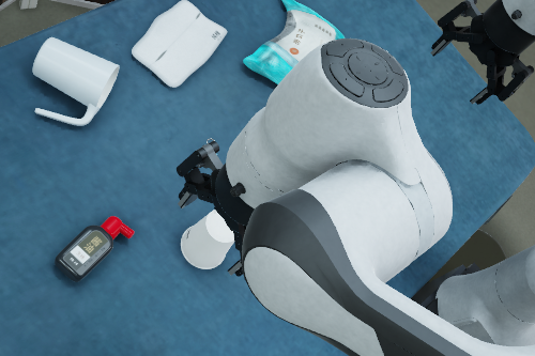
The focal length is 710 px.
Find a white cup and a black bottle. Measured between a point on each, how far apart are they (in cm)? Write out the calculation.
White cup: pixel (72, 77), depth: about 106.3 cm
Black bottle: pixel (87, 244), depth: about 99.6 cm
Offset in the image plane: about 24.7 cm
Depth offset = 106.3 - 99.6 = 6.7 cm
Distance = sqrt(offset in the image plane^2 + depth offset^2) = sqrt(24.7^2 + 6.7^2) = 25.6 cm
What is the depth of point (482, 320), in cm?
115.9
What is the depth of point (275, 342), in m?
1.089
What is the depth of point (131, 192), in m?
1.092
